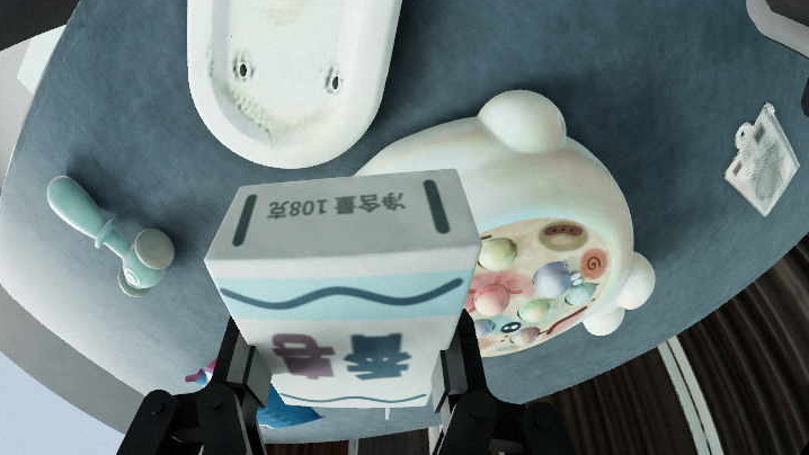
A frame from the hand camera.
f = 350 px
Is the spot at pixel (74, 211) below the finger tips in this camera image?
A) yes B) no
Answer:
B
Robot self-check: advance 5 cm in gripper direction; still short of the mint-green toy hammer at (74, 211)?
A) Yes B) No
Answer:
A
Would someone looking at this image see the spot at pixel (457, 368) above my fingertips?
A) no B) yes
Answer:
A
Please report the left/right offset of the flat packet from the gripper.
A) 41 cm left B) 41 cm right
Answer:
B
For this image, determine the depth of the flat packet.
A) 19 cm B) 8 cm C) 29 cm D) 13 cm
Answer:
A
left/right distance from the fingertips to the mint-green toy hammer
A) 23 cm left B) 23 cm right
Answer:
A
